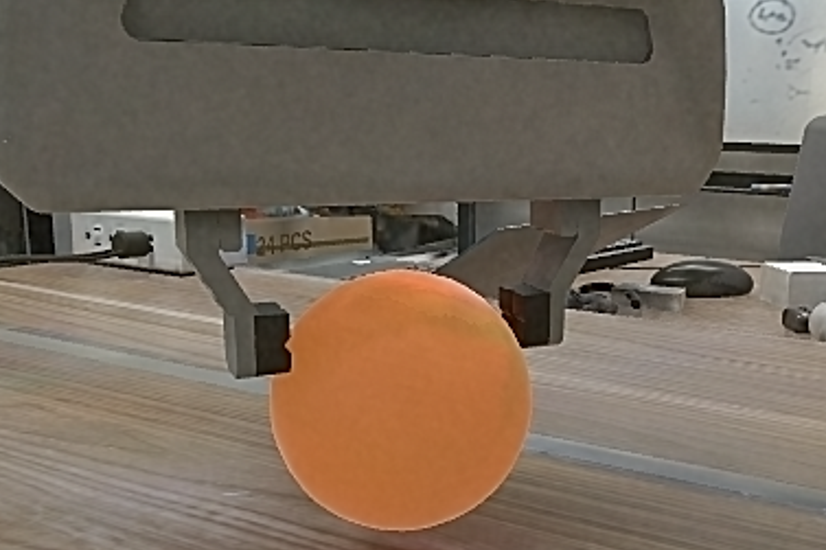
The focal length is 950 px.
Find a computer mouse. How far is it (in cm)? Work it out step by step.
Pixel: (697, 285)
Endpoints: (650, 278), (750, 278)
Size in the image = 750 - 650 = 100 px
Actual size ≈ 11.4 cm
Distance from the camera = focal length * actual size / size in the image = 950 * 11.4 / 100 = 108.3 cm
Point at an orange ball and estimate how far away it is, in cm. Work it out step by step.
Pixel: (375, 417)
Endpoints: (350, 521), (453, 280)
Size in the image = sqrt((453 - 350)^2 + (521 - 280)^2) = 262 px
Actual size ≈ 7.3 cm
Distance from the camera = focal length * actual size / size in the image = 950 * 7.3 / 262 = 26.5 cm
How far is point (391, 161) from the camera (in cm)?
24.9
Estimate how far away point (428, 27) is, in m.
0.25
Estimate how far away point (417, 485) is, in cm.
25.5
